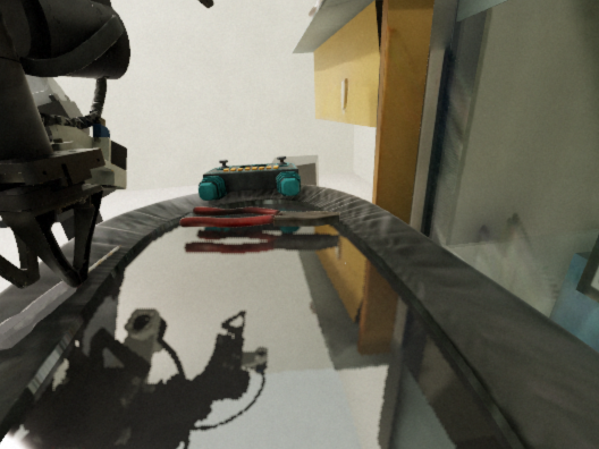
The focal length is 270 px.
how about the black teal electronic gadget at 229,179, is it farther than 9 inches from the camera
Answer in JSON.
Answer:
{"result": true}
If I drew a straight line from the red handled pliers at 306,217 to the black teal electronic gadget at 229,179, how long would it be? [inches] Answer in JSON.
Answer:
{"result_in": 7.2}
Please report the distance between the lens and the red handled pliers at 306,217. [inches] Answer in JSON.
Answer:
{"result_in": 12.9}
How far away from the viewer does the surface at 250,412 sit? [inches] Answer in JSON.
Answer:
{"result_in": 5.6}
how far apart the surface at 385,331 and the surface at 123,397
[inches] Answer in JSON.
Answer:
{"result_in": 6.4}
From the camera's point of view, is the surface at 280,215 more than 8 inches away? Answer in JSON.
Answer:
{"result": true}
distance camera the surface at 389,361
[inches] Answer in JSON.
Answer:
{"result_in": 6.5}
